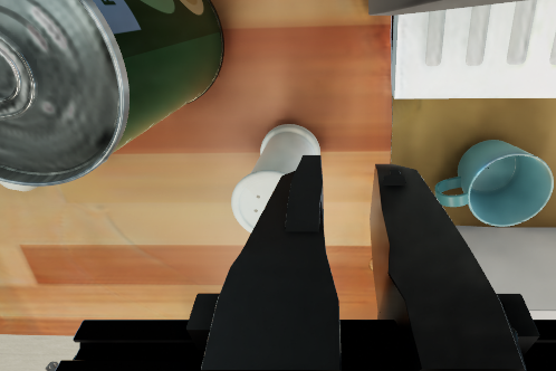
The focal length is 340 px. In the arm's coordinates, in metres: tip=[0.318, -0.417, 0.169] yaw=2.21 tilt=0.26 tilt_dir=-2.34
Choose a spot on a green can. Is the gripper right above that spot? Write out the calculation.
Green can: at (134, 19)
Spot straight below the gripper: (346, 106)
Error right in the picture ~ -0.058 m
Error up in the picture ~ 0.042 m
Picture right, in the arm's axes = (cos(yaw), sin(yaw)) = (cos(2.21), sin(2.21)) = (-0.597, 0.803)
Picture up, in the arm's axes = (-sin(yaw), cos(yaw)) = (-0.803, -0.597)
Move = error right * picture right + error up * picture up = -0.058 * (-0.597, 0.803) + 0.042 * (-0.803, -0.597) = (0.001, -0.072) m
Goal = tip + move = (0.318, -0.417) + (0.001, -0.072) = (0.319, -0.489) m
Length of the move = sqrt(0.001**2 + (-0.072)**2) = 0.072 m
Lined up (within 0.02 m)? 0.072 >= 0.02, so no
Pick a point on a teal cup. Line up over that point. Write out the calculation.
Teal cup: at (506, 188)
Spot straight below the gripper: (346, 106)
Error right in the picture ~ 0.133 m
Error up in the picture ~ -0.096 m
Picture right, in the arm's axes = (cos(yaw), sin(yaw)) = (cos(2.21), sin(2.21)) = (-0.597, 0.803)
Picture up, in the arm's axes = (-sin(yaw), cos(yaw)) = (-0.803, -0.597)
Move = error right * picture right + error up * picture up = 0.133 * (-0.597, 0.803) + (-0.096) * (-0.803, -0.597) = (-0.002, 0.164) m
Goal = tip + move = (0.318, -0.417) + (-0.002, 0.164) = (0.316, -0.253) m
Length of the move = sqrt((-0.002)**2 + 0.164**2) = 0.164 m
Lined up already (within 0.02 m)? 0.164 >= 0.02, so no
